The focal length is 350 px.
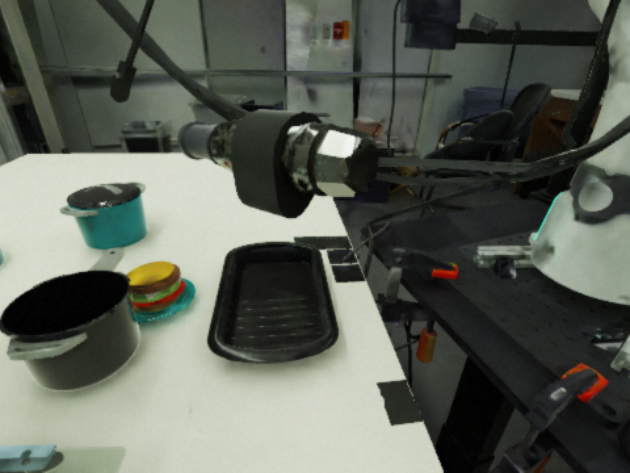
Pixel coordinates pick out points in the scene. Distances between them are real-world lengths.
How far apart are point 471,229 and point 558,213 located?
22.2 cm

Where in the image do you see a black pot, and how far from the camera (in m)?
[54,337], 0.325 m

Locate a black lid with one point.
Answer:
[105,191]

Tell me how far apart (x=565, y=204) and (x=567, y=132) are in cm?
8.8

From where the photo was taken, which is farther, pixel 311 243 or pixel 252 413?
pixel 311 243

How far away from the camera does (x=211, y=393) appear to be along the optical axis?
0.37 metres

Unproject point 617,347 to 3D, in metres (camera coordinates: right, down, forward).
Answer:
(0.329, 0.121, 0.371)

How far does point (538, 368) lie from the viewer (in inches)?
14.77

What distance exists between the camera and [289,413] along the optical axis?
350 millimetres

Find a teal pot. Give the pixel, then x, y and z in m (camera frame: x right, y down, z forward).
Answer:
(131, 222), at (-0.324, -0.024, 0.616)

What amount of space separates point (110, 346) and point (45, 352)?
6.2 centimetres

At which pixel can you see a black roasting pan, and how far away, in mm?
(294, 296), 510 mm

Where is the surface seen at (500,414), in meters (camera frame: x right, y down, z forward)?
(0.274, 0.263, 0.506)

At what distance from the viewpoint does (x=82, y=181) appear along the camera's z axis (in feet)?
2.97

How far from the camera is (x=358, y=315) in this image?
1.573 feet

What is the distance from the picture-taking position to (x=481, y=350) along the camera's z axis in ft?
1.32

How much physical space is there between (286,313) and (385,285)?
4.713ft

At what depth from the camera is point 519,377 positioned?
1.210 feet

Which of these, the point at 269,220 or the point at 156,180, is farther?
the point at 156,180

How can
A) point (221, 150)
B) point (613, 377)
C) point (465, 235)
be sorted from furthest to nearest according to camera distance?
1. point (465, 235)
2. point (613, 377)
3. point (221, 150)

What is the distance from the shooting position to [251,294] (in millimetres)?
510
